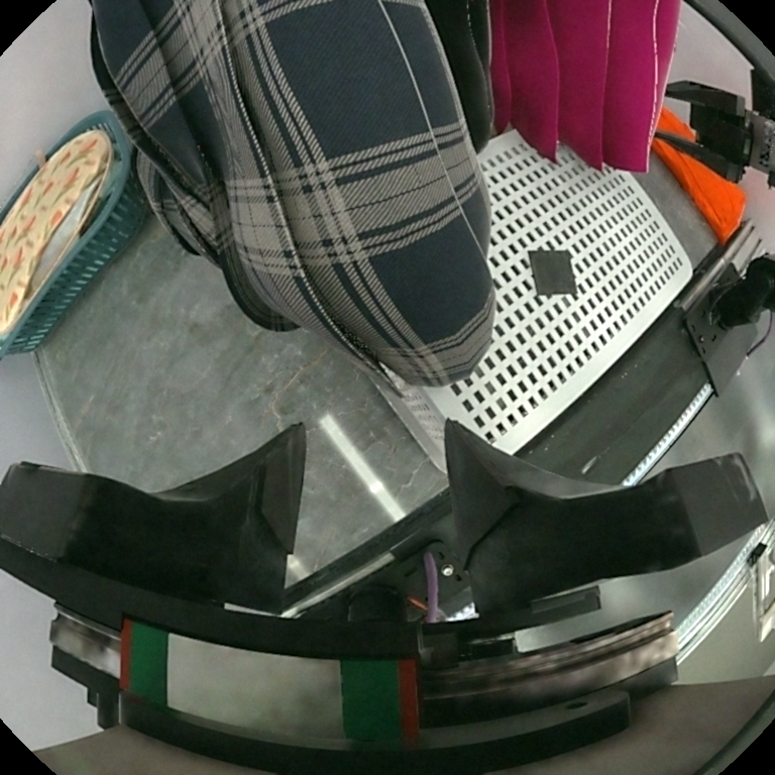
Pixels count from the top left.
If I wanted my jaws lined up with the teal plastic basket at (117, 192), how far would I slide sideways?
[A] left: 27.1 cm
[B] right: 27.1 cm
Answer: [A]
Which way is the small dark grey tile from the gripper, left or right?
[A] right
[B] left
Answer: [A]
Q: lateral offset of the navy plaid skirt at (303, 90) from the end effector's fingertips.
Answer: left: 1.6 cm
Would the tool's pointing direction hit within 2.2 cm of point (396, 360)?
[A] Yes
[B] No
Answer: [A]
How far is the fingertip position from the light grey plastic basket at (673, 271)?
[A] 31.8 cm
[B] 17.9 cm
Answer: [A]
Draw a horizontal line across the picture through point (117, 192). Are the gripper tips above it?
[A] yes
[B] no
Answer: [B]
